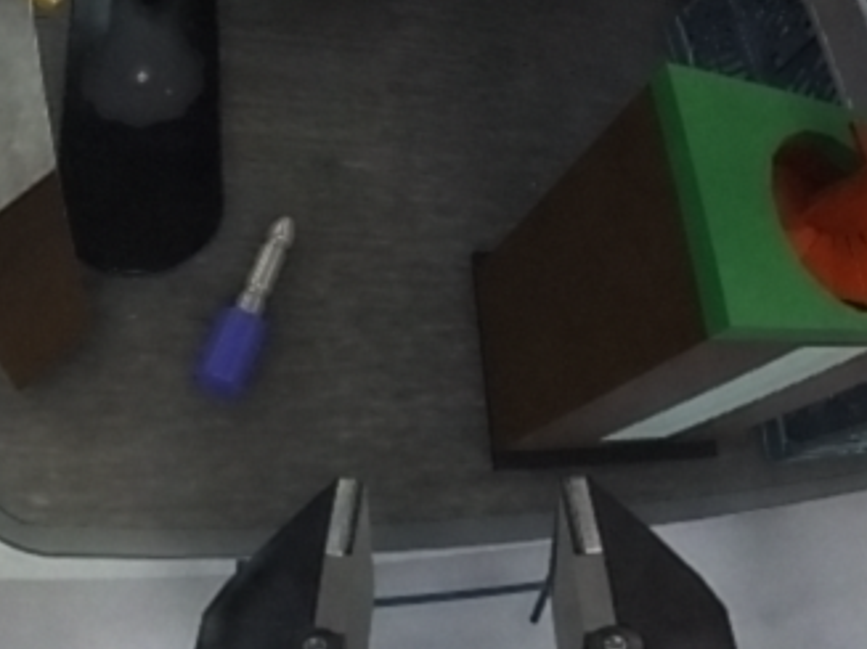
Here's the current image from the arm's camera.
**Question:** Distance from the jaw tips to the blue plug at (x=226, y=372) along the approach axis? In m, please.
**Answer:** 0.149 meters

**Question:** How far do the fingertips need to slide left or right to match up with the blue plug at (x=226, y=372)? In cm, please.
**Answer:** left by 9.1 centimeters

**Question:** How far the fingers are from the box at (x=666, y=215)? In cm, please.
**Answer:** 12.7 centimeters

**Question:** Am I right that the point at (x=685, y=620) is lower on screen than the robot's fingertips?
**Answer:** yes

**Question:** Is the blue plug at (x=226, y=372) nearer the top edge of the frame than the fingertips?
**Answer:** yes

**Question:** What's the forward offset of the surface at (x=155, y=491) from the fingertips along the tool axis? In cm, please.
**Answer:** 12.4 centimeters

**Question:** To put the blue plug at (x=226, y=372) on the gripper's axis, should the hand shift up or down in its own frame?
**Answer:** down

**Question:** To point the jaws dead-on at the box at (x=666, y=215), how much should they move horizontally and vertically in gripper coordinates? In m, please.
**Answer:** right by 0.062 meters; up by 0.029 meters

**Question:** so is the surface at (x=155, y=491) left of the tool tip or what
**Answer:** yes

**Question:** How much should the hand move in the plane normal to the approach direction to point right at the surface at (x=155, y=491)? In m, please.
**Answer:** left by 0.121 meters; down by 0.091 meters

